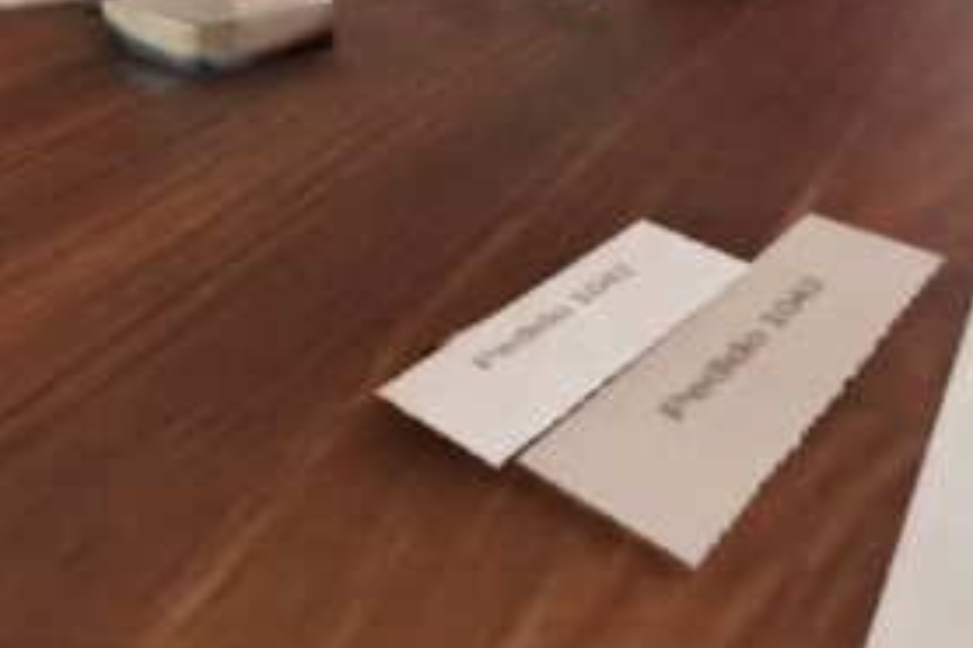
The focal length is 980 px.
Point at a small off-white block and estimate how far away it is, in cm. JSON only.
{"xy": [204, 26], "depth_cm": 19.3}
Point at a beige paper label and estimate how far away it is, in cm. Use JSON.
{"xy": [743, 394], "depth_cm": 12.5}
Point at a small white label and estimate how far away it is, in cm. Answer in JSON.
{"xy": [519, 355], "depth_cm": 12.5}
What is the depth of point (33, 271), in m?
0.144
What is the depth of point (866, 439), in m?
0.122
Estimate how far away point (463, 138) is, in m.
0.182
